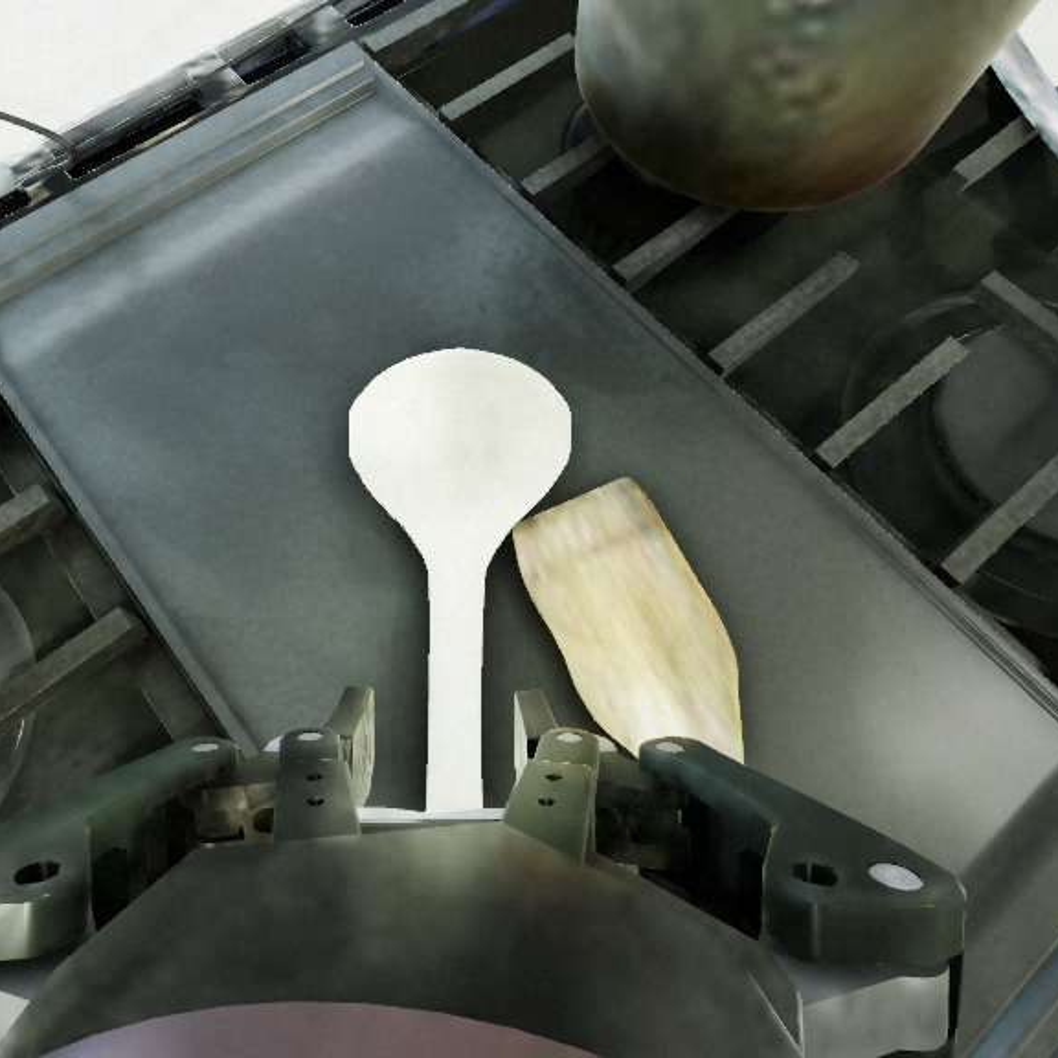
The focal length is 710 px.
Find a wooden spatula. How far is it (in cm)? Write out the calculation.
Location: (619, 590)
Edges: (569, 673), (710, 603)
Size in pixels = √((710 − 569)² + (673 − 603)²) = 157 px
Actual size ≈ 5.6 cm
Distance = focal length × actual size ÷ size in pixels = 710 × 5.6 ÷ 157 = 25.3 cm
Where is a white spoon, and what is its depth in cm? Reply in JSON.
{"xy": [495, 454], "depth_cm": 27.5}
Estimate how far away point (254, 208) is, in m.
0.33
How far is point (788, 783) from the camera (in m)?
0.24
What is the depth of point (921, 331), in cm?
34.9
